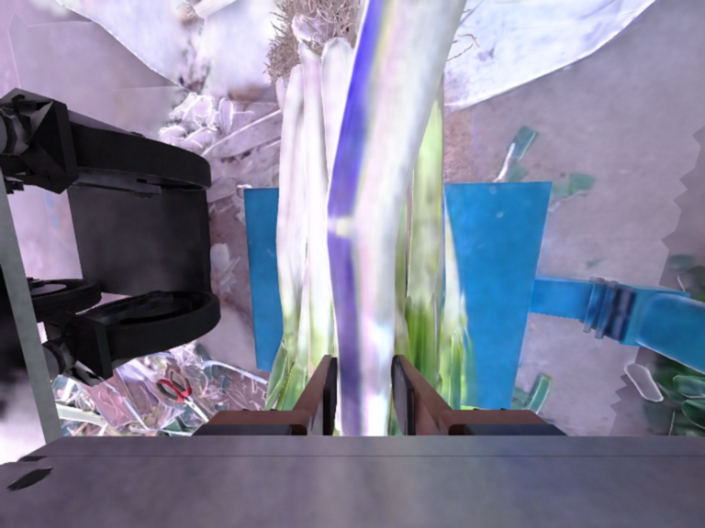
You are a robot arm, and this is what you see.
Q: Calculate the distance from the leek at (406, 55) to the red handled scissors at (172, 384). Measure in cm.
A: approx 76.9 cm
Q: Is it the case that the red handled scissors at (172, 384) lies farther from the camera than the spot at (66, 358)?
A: Yes.
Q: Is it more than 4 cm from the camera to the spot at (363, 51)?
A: Yes.
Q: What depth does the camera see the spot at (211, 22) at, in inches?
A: Estimated at 15.2 in.
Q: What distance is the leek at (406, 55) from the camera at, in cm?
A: It's 7.3 cm away.
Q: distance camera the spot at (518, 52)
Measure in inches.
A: I'd say 12.8 in.
